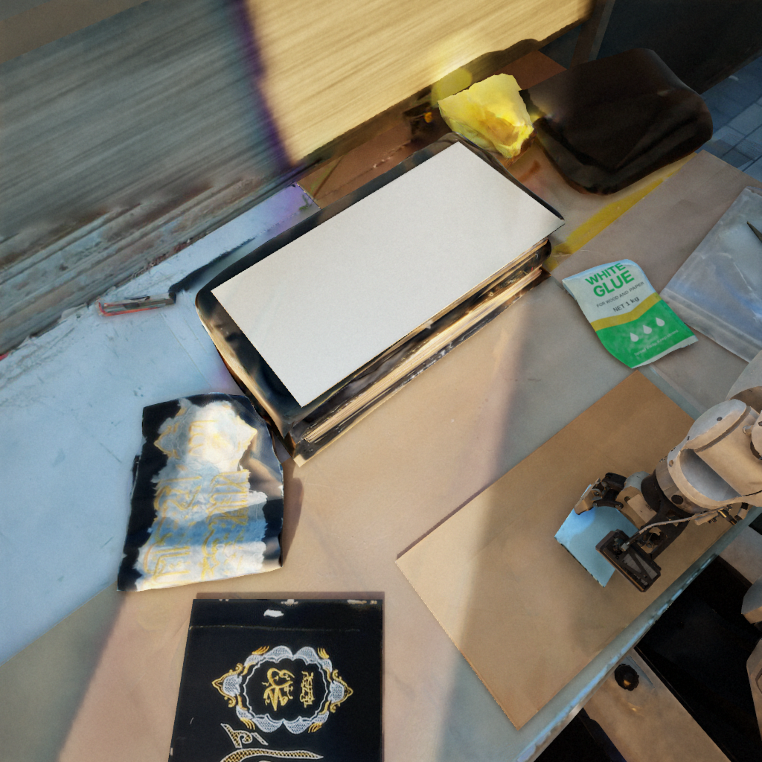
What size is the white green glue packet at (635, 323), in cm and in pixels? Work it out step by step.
Real size ≈ 20.9 cm
Edge pixels: (590, 268), (662, 356)
Size in pixels = √((662 - 590)² + (356 - 268)²) = 114 px
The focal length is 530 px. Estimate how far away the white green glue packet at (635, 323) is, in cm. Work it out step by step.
Distance from the camera = focal length × real size / size in pixels = 530 × 20.9 / 114 = 97.2 cm
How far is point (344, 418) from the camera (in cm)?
91.0
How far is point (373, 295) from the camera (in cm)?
84.3
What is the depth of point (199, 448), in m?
0.900
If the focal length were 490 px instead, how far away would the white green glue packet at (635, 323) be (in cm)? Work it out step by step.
Distance from the camera = focal length × real size / size in pixels = 490 × 20.9 / 114 = 89.8 cm
